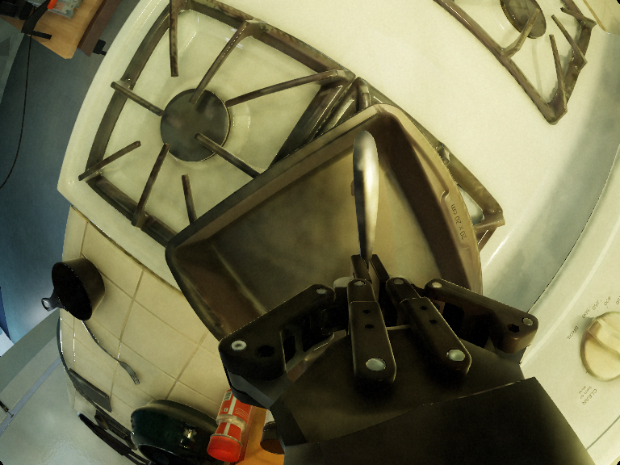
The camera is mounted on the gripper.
<question>I need to know which of the spot at column 269, row 391 and the red spice jar located at column 235, row 409 is farther from the camera. Answer in JSON.</question>
<answer>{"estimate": "red spice jar located at column 235, row 409"}</answer>
<question>The spot at column 178, row 261 is how far from the camera, in mm? Answer in JSON.</question>
<answer>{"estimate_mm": 201}</answer>
<question>Is the burner grate located at column 324, row 74 located more distant from the camera compared to the silver spoon located at column 369, row 190? Answer in JSON.</question>
<answer>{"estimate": true}</answer>
<question>Give the depth of the small black container located at column 81, row 274 relative to the camera. [mm] Answer in JSON.</question>
<answer>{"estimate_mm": 252}</answer>
<question>how far away is the spot at column 164, row 231 from the camera in this shot
[mm] Answer in JSON.</question>
<answer>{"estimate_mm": 267}</answer>
<question>Which is the more distant of the spot at column 156, row 121 and the spot at column 73, row 94? Answer in JSON.</question>
<answer>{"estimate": "spot at column 73, row 94"}</answer>
<question>Estimate depth: the spot at column 152, row 41. [mm] Answer in JSON.</question>
<answer>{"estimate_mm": 202}</answer>
<question>From this vantage point, how far off is the spot at column 447, row 146, in mm? Answer in JSON.</question>
<answer>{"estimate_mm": 241}</answer>
